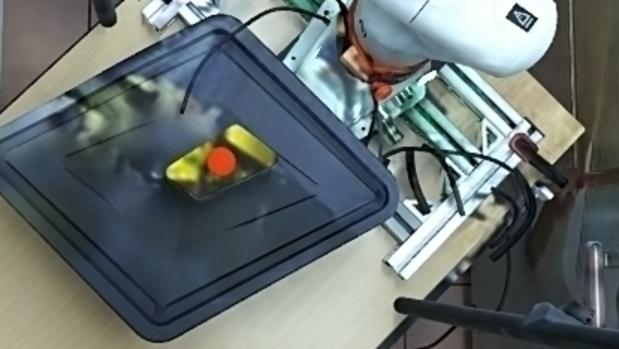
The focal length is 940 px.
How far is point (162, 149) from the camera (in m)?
1.097
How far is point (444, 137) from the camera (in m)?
1.292
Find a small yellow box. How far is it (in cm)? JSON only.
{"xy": [205, 180], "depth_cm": 103.8}
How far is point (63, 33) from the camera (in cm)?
201.8
